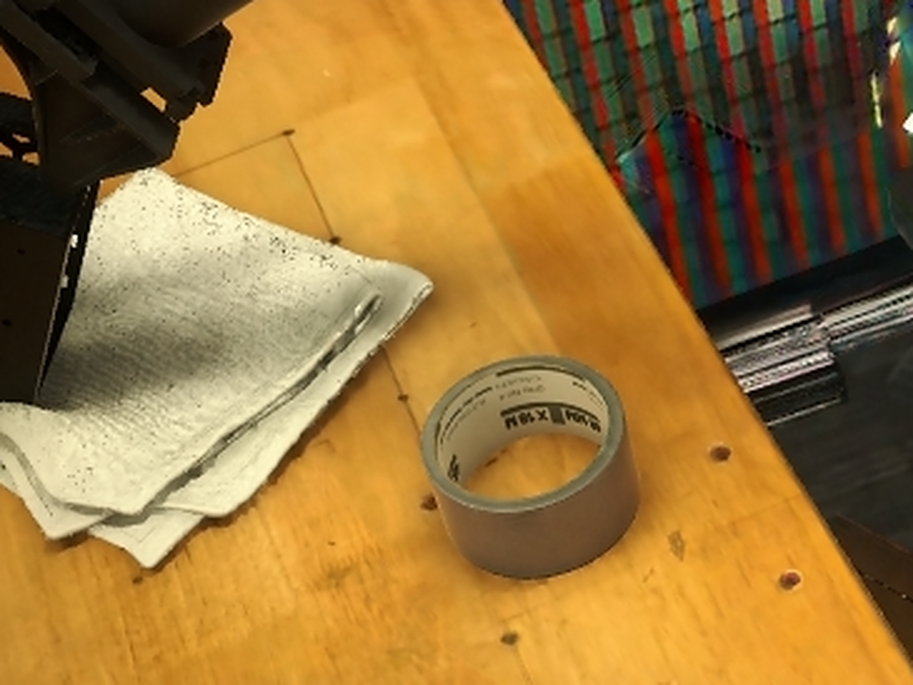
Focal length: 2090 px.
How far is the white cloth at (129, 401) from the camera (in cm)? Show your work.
Real size ≈ 19.5 cm
Edges: (32, 512), (282, 227)
Apparent size = √((282 - 32)² + (512 - 227)²) = 379 px
Distance = focal length · real size / apparent size = 2090 · 19.5 / 379 = 107.5 cm
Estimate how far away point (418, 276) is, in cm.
104.4
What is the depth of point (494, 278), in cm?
105.2
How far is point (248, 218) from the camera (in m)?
1.099
